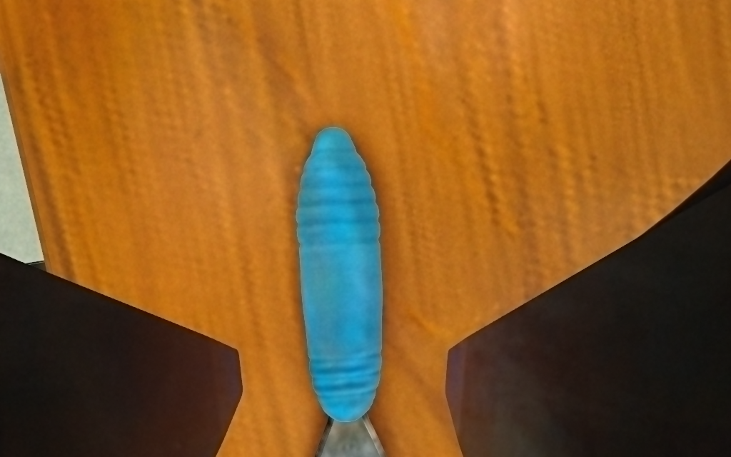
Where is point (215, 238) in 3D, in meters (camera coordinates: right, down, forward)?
(-0.046, 0.003, 0.123)

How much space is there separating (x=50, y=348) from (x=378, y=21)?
0.12 m

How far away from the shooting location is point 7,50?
12.0 cm

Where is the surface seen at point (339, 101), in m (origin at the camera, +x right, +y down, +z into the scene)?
(-0.008, -0.038, 0.121)

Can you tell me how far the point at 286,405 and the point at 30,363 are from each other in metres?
0.10

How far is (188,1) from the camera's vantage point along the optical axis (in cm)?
12.0

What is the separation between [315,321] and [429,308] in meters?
0.04

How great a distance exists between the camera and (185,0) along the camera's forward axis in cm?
12.0

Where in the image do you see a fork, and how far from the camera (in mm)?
[342,208], 106 mm

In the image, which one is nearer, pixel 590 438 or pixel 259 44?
pixel 590 438

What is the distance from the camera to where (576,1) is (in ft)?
0.39

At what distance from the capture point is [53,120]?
12.1cm

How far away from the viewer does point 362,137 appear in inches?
4.80

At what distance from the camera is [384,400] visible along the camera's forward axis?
0.13 m

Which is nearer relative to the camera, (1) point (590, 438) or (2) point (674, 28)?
(1) point (590, 438)

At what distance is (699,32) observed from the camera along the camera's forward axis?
0.12 metres

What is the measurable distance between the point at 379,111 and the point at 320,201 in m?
0.04

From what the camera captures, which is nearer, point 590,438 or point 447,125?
point 590,438
